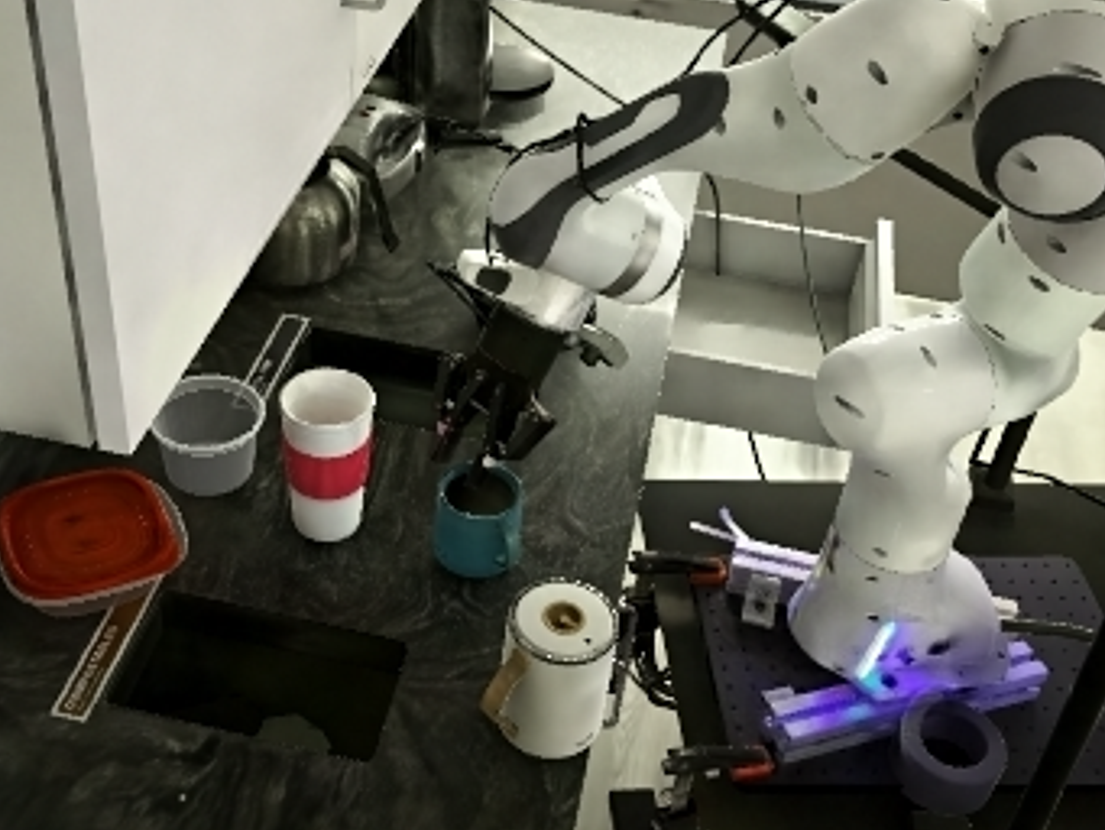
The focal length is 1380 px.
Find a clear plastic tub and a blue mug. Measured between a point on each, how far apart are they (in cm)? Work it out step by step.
Clear plastic tub: at (196, 452), depth: about 136.2 cm
Blue mug: at (490, 510), depth: about 138.5 cm
Gap in the image plane: about 29.7 cm
Depth gap = 138.5 - 136.2 = 2.3 cm
Distance = sqrt(gap in the image plane^2 + depth gap^2) = sqrt(29.7^2 + 2.3^2) = 29.8 cm
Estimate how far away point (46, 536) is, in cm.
128.5
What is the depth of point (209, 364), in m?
1.581
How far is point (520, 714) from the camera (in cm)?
117.1
